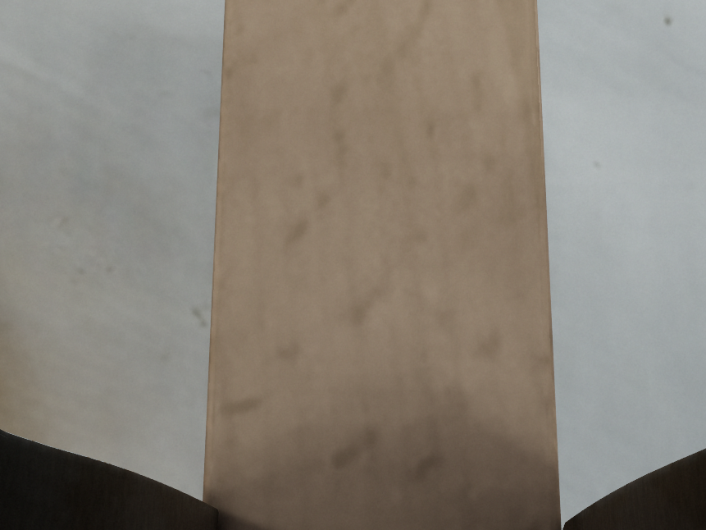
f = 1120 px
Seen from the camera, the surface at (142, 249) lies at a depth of 208 mm.
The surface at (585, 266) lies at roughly 206 mm from the camera.
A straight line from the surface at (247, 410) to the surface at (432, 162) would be 27 mm long.
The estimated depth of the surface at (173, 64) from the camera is 209 mm.
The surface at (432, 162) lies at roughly 101 mm from the camera.
